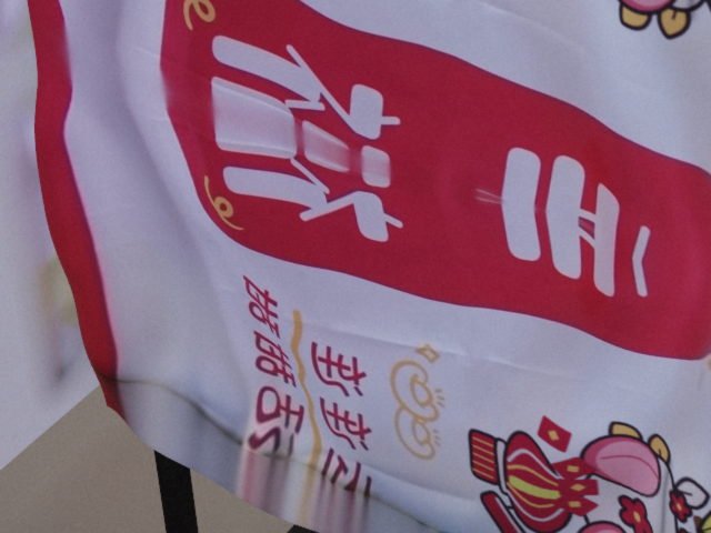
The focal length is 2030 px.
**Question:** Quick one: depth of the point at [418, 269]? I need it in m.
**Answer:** 2.03m

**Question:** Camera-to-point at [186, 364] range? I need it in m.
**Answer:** 2.40m

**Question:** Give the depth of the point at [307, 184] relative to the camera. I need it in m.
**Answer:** 2.06m

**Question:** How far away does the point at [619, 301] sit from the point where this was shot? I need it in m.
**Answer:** 1.89m

